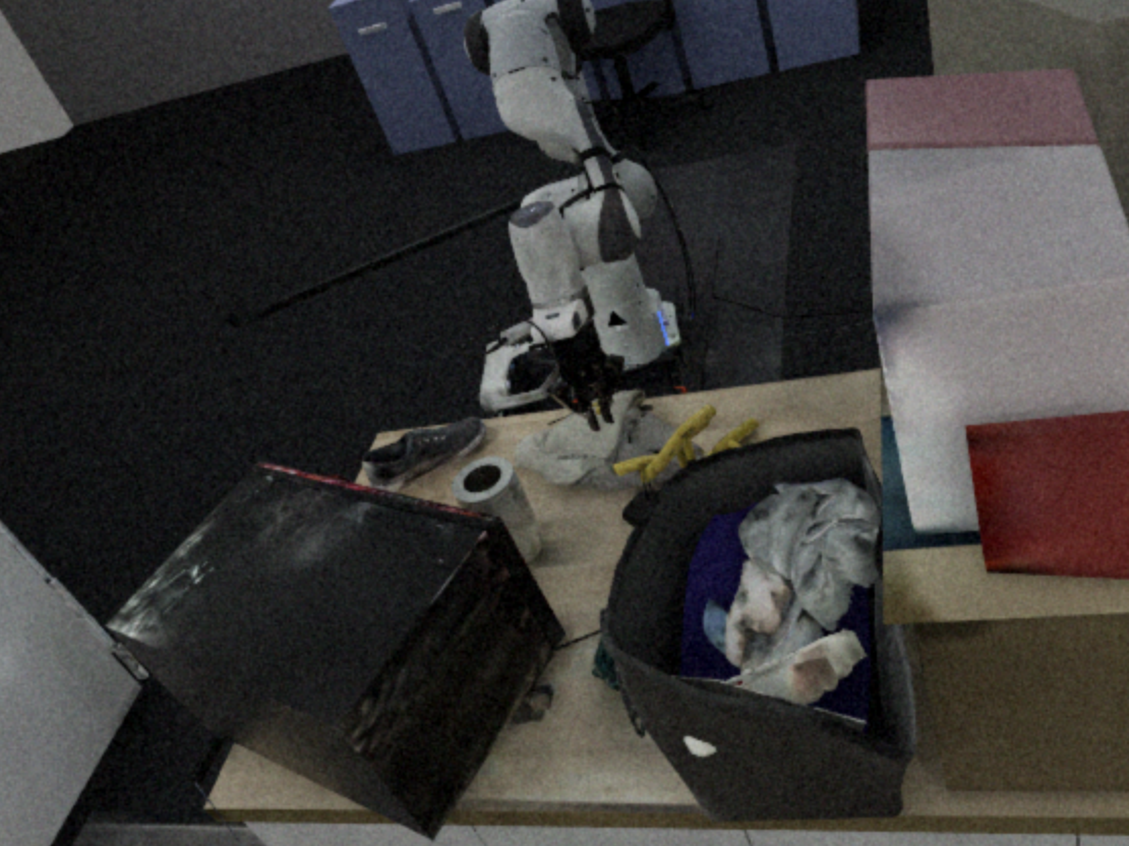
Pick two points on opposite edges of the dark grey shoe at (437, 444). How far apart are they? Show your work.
Physical size ≈ 23.2 cm
Endpoints: (368, 477), (483, 423)
Size in pixels = sqrt((483 - 368)^2 + (477 - 423)^2) = 127 px
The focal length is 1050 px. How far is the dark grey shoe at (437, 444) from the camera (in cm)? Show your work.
Distance = focal length * physical size / size in pixels = 1050 * 23.2 / 127 = 191.8 cm
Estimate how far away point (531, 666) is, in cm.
145.2
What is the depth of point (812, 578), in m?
1.120
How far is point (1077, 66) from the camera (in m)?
1.145
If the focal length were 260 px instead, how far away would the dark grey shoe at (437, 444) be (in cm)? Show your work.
Distance = focal length * physical size / size in pixels = 260 * 23.2 / 127 = 47.5 cm
